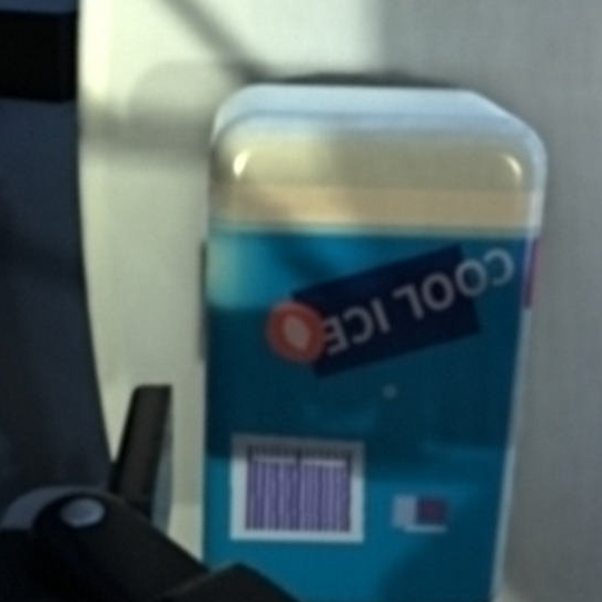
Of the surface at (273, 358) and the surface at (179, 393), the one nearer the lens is the surface at (273, 358).
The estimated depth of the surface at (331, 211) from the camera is 16.2 cm.
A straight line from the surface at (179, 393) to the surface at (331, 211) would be 7.3 cm long.
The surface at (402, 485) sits 18.1 cm from the camera.
